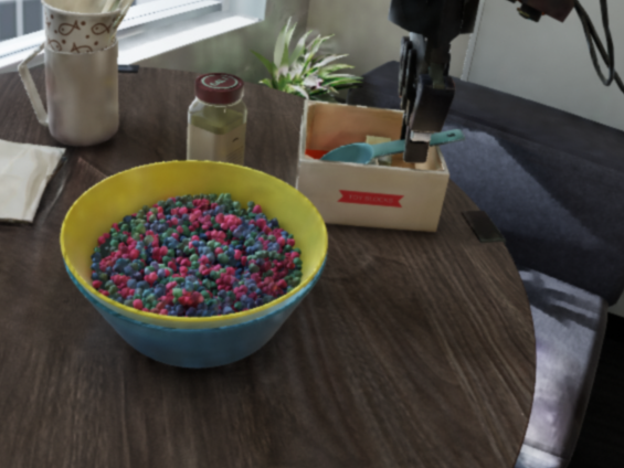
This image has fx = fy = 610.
Q: Which of the tall cream container near <77, 116> and the blue bowl near <230, 349> is the camera farther from? Answer in a sentence.
A: Of the tall cream container near <77, 116> and the blue bowl near <230, 349>, the one farther from the camera is the tall cream container.
Q: depth of the yellow dish near <108, 208>
Answer in a sentence.
A: Relative to the camera, the yellow dish near <108, 208> sits at a depth of 42.8 cm.
Q: Which one's further back, point <222, 402> or point <478, 68>? Answer in a sentence.
A: Looking at point <222, 402> and point <478, 68>, the one further back is point <478, 68>.
Q: Which has the larger distance to the camera, point <563, 163> or point <124, 439>? Answer in a sentence.
A: Of the pair point <563, 163> and point <124, 439>, the one farther out is point <563, 163>.
Q: I want the depth gap: how far behind point <21, 378> is point <549, 429>? Answer in a sentence.
A: In this image, point <549, 429> is behind point <21, 378> by roughly 78.8 cm.
Q: Work out how far point <596, 99> is from the camera's viewpoint. Answer in a sentence.
A: From the lens, point <596, 99> is about 156.3 cm away.
